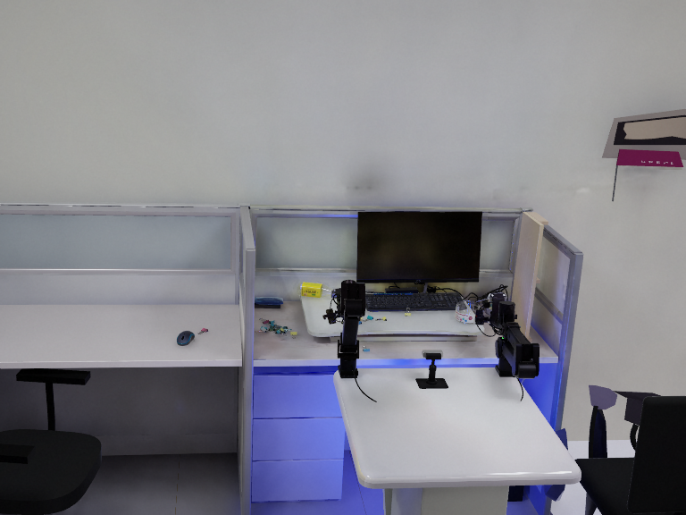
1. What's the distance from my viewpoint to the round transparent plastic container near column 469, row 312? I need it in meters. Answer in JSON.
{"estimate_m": 3.86}
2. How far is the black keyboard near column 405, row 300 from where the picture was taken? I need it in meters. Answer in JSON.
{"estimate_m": 4.04}
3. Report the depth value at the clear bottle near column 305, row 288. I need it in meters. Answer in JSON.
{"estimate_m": 4.08}
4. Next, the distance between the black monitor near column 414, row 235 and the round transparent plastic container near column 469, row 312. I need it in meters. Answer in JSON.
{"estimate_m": 0.43}
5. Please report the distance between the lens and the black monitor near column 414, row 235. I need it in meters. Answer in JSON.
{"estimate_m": 4.05}
